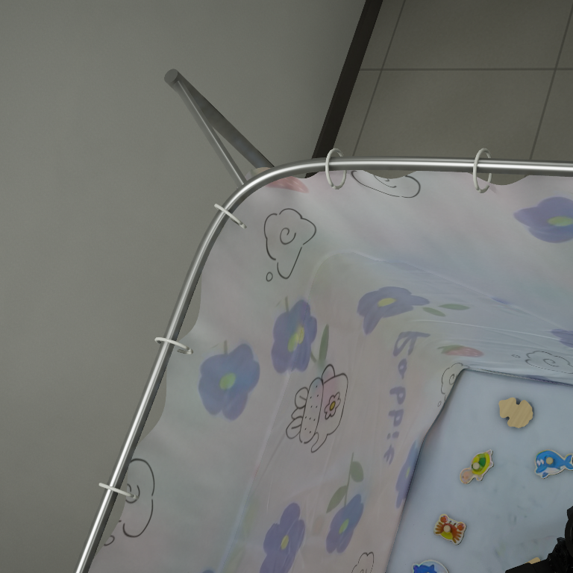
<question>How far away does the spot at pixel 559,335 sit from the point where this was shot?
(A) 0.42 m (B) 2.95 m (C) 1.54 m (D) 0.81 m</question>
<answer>(C)</answer>
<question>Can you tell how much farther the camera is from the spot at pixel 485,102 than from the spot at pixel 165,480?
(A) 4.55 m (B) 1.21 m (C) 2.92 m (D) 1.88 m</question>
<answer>(D)</answer>
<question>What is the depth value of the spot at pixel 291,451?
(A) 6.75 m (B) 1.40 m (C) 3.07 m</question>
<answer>(B)</answer>
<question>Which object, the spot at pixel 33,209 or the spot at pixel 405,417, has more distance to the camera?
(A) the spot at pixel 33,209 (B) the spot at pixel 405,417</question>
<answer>(A)</answer>
